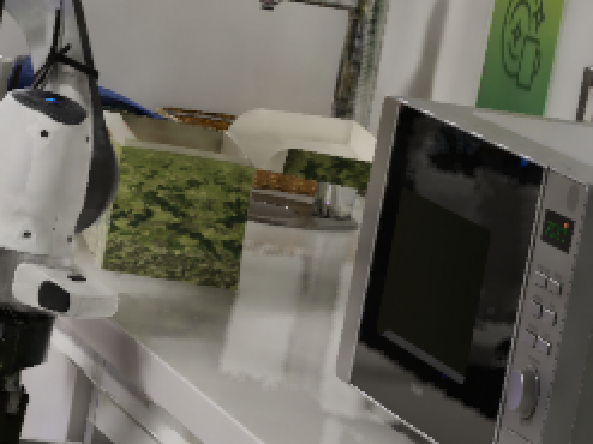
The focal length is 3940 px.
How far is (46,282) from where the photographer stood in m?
3.339

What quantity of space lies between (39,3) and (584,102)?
28.39 inches

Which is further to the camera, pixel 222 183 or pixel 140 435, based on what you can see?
pixel 222 183

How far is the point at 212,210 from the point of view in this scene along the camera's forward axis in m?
3.739

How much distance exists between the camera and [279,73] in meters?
4.689

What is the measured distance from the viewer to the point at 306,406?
10.516 ft

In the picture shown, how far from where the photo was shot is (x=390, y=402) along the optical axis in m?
3.152

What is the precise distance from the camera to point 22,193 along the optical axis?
131.52 inches

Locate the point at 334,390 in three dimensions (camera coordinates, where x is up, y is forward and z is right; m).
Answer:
(-0.141, 3.309, 0.032)

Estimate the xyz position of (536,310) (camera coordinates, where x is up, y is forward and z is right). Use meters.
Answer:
(-0.065, 2.896, 0.176)

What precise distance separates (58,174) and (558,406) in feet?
2.111

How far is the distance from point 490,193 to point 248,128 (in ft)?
3.282

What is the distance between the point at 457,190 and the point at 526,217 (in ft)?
0.473

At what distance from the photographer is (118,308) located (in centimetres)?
353.0

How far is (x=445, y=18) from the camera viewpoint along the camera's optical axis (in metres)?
4.433

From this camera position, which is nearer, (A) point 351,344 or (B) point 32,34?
(A) point 351,344

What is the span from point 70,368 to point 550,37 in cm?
79.3

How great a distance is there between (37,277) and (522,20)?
1.011 m

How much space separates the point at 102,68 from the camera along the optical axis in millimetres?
4624

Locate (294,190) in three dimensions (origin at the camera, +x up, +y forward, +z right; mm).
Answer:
(36, 4562, -3)
